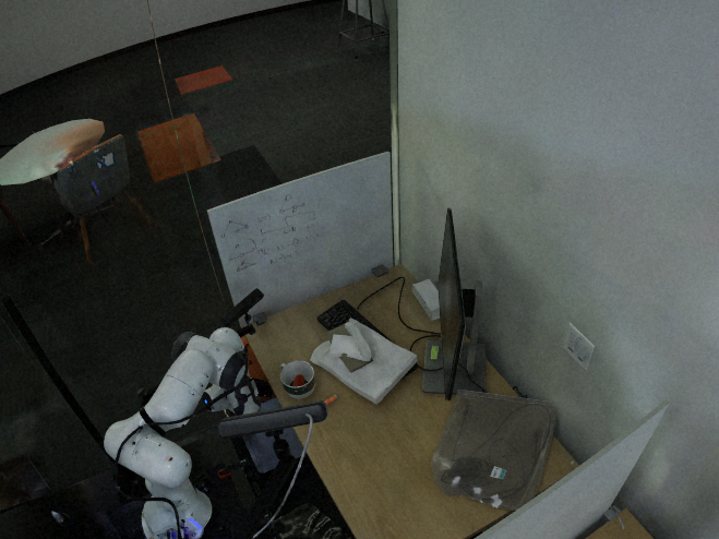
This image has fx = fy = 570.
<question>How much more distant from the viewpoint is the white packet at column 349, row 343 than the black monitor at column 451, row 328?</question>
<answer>Approx. 0.40 m.</answer>
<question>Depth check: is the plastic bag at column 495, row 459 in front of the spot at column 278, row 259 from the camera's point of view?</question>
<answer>Yep.</answer>
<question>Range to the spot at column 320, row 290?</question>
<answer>Approx. 2.38 m.</answer>
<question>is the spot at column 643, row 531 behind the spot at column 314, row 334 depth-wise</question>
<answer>Nope.</answer>
